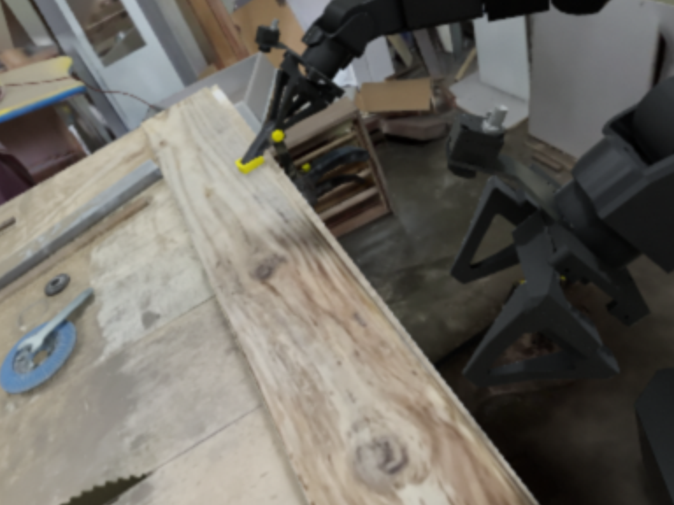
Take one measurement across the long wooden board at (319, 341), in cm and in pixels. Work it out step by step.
Physical span ≈ 14.4 cm
Opposite edges: (258, 389), (373, 299)
Apparent span = √((373 - 258)² + (389 - 299)²) = 146 px
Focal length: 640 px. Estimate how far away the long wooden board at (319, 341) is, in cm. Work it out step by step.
Distance from the camera = focal length · physical span / apparent span = 640 · 14.4 / 146 = 63.1 cm
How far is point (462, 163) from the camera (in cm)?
36.2
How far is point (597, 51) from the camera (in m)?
1.87
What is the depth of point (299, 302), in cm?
68.5
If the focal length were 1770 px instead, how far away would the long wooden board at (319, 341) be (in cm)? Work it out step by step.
Distance from the camera = focal length · physical span / apparent span = 1770 · 14.4 / 146 = 174.6 cm
